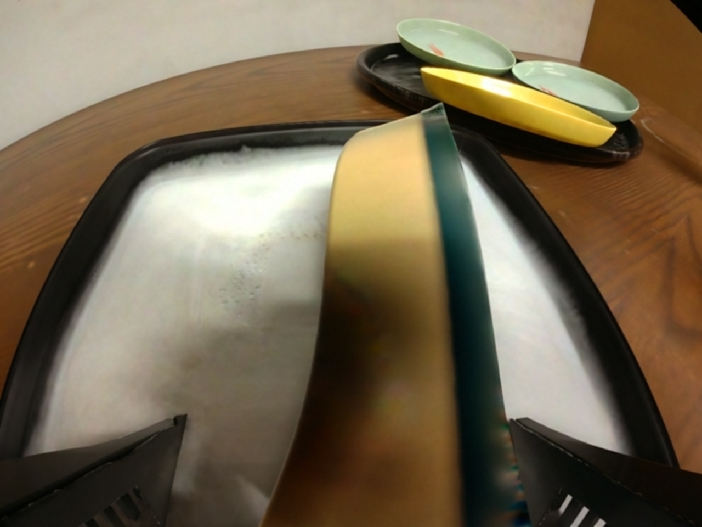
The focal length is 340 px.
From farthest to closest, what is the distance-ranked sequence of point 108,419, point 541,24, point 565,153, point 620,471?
point 541,24 > point 565,153 > point 108,419 > point 620,471

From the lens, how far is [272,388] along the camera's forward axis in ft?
0.272

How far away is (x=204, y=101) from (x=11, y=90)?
336 mm

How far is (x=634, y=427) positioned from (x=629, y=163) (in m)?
0.321

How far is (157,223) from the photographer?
0.132 meters

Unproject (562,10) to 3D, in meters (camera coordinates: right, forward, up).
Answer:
(0.564, 0.594, 0.674)

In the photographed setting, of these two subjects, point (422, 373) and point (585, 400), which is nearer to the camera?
point (422, 373)

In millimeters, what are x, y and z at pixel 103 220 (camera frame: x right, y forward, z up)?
(-108, 119, 18)

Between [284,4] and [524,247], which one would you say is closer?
[524,247]

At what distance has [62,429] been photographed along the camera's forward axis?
6.5 centimetres

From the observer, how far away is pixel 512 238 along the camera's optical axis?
0.123 m

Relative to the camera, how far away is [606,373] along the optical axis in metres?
0.078

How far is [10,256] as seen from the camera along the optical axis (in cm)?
14.8

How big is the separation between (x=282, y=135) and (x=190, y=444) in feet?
0.447

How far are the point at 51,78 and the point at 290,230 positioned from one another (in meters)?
0.486

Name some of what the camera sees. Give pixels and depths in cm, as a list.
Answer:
- pale green plate (431, 39): 44.1 cm
- tan sponge (445, 461): 3.4 cm
- yellow plate (479, 93): 19.7 cm

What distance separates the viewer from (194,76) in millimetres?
382

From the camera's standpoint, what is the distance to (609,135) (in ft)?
0.641
